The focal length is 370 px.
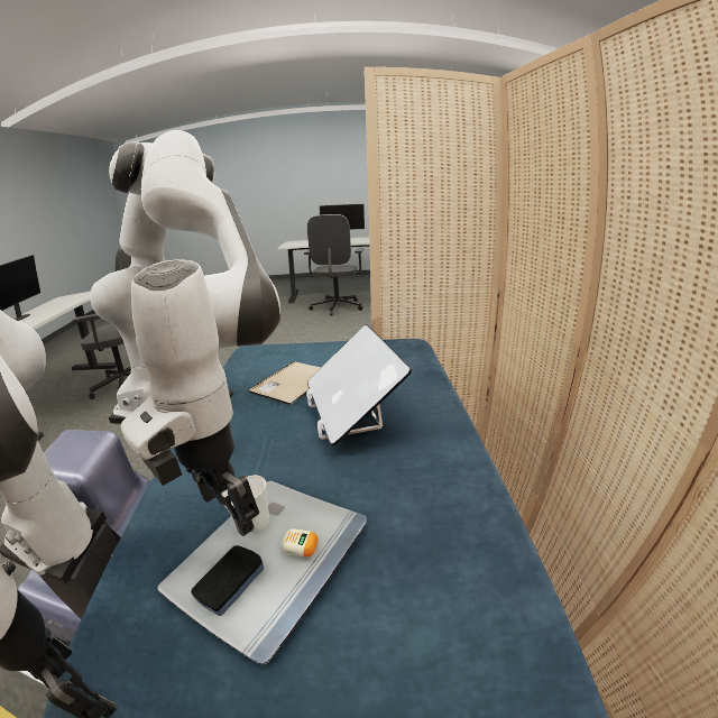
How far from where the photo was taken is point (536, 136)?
90.8 centimetres

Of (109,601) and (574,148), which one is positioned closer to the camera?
(109,601)

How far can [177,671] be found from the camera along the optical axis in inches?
12.24

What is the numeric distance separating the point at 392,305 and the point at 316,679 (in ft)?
3.912

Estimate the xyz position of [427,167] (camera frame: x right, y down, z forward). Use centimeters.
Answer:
(24.0, -66.4, 114.5)

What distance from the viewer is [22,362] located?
1.231 ft

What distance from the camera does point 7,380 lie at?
194 millimetres

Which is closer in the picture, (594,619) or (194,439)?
(194,439)

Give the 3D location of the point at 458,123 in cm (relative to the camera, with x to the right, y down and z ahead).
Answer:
(34.8, -82.5, 107.7)

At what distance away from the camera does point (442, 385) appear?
1.013 metres

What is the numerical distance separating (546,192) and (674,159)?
1.647 ft

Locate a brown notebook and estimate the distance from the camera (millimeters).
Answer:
[295,378], 1060 millimeters

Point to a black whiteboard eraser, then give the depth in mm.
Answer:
(227, 577), 430 mm

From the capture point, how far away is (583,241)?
817 mm

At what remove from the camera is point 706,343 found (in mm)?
452

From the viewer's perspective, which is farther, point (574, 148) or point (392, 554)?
point (574, 148)

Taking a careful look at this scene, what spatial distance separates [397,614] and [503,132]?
1.417 meters

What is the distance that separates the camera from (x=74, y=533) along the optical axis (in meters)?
0.448

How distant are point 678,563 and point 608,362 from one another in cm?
51.0

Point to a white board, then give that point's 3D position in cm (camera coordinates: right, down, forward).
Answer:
(358, 364), at (-0.1, 1.2, 85.1)
